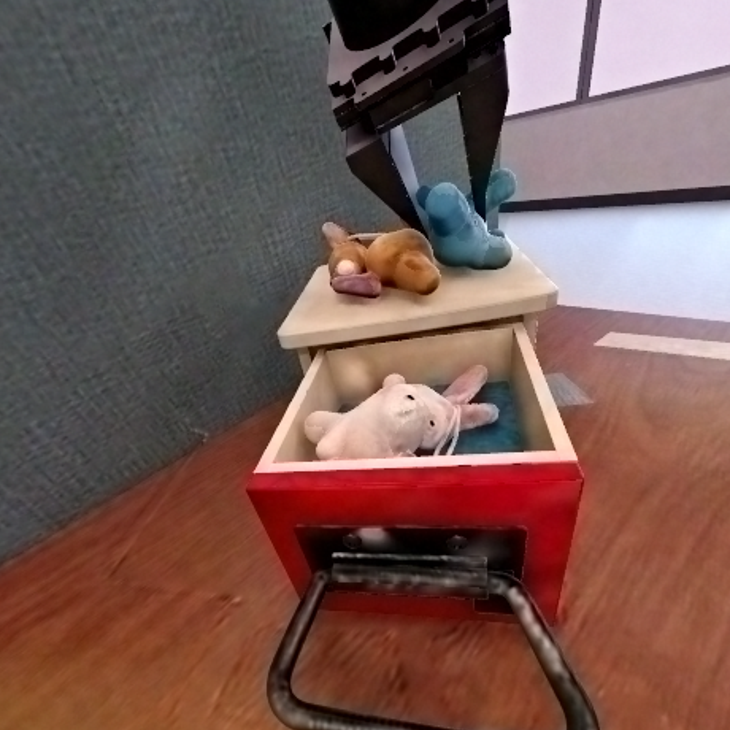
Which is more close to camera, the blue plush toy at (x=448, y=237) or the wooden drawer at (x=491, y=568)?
The wooden drawer.
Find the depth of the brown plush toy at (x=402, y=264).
Roughly 23.8 centimeters.
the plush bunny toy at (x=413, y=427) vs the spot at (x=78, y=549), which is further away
The spot at (x=78, y=549).
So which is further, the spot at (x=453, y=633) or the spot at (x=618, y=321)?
The spot at (x=618, y=321).
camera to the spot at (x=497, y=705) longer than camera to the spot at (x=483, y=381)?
No.
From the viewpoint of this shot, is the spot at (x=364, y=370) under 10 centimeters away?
No.
